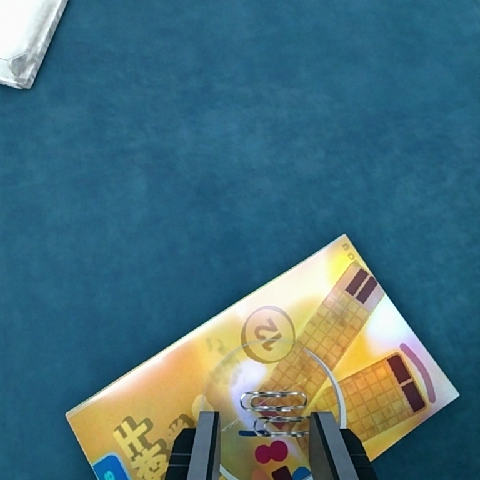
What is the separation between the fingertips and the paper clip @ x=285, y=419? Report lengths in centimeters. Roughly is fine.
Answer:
The paper clip @ x=285, y=419 is 3 centimeters away.
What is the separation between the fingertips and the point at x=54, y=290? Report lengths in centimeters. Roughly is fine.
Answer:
The point at x=54, y=290 is 14 centimeters away.
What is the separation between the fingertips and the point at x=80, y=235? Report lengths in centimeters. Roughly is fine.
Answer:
The point at x=80, y=235 is 15 centimeters away.
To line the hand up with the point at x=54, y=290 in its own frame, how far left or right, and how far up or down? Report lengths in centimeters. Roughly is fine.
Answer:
It's 11 centimeters to the left and 2 centimeters up in the gripper's frame.
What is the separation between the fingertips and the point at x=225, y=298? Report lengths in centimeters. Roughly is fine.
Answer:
The point at x=225, y=298 is 9 centimeters away.
